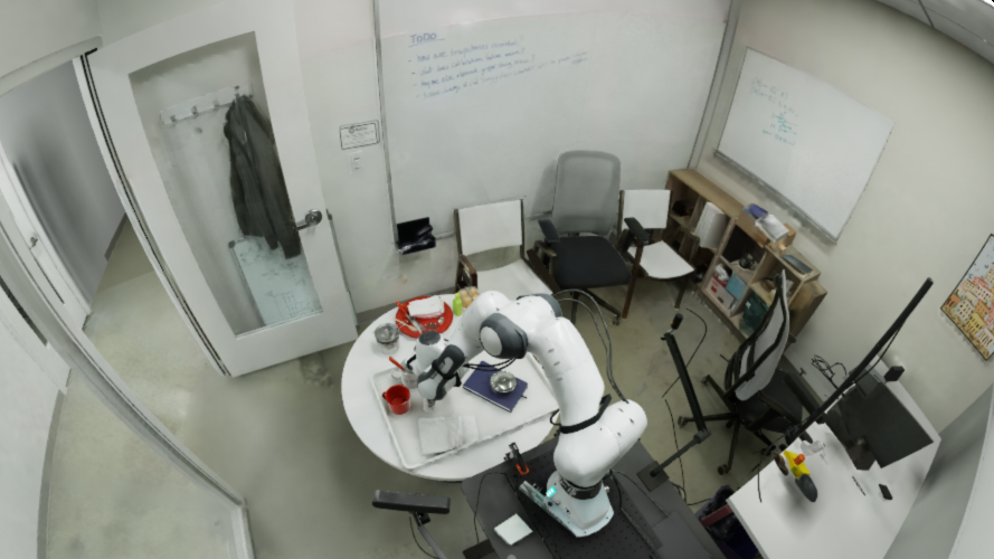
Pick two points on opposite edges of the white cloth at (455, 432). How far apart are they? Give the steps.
Real size: about 20.8 cm
Opposite edges: (420, 437), (477, 429)
Size in pixels = sqrt((477 - 420)^2 + (437 - 429)^2) = 58 px
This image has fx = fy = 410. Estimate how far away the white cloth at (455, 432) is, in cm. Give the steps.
Depth = focal length * real size / size in pixels = 410 * 20.8 / 58 = 147.0 cm
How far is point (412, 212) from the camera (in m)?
2.338
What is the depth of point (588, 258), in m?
2.602
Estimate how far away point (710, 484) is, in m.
2.035
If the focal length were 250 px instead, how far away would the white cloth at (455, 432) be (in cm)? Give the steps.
Depth = focal length * real size / size in pixels = 250 * 20.8 / 58 = 89.7 cm
